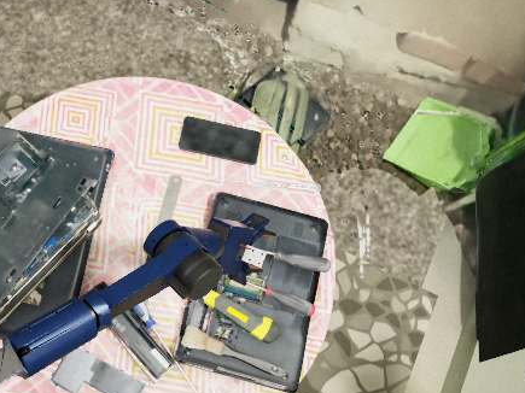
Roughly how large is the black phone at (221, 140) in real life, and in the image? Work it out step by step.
True size ≈ 16.0 cm
Opposite edges: (181, 132), (259, 149)
Apparent size = √((259 − 181)² + (149 − 132)²) = 80 px
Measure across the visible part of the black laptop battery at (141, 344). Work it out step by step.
True size ≈ 5.2 cm
Opposite edges: (129, 355), (151, 337)
Apparent size = √((151 − 129)² + (355 − 337)²) = 28 px
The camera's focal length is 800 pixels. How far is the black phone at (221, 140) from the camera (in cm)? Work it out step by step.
Depth = focal length × true size / apparent size = 800 × 16.0 / 80 = 160.0 cm
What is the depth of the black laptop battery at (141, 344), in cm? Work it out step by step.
Depth = focal length × true size / apparent size = 800 × 5.2 / 28 = 148.6 cm
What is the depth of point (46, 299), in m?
1.46
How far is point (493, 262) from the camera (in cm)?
202.3
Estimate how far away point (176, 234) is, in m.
1.11
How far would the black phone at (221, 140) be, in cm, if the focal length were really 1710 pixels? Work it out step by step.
Depth = focal length × true size / apparent size = 1710 × 16.0 / 80 = 342.0 cm
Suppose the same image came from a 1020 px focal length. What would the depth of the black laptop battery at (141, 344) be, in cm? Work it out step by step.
Depth = focal length × true size / apparent size = 1020 × 5.2 / 28 = 189.4 cm
